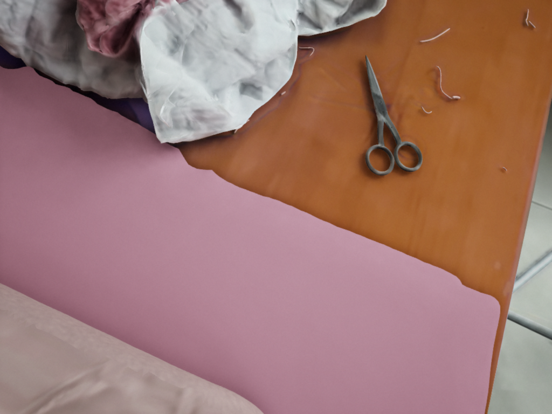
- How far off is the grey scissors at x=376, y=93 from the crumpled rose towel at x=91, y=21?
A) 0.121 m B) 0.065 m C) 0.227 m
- C
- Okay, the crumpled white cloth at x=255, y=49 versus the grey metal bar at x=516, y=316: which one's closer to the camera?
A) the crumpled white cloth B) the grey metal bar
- A
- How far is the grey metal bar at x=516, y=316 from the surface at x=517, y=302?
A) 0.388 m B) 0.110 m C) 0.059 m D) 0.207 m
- B
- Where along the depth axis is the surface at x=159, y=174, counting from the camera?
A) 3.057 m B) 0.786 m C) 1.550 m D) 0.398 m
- D
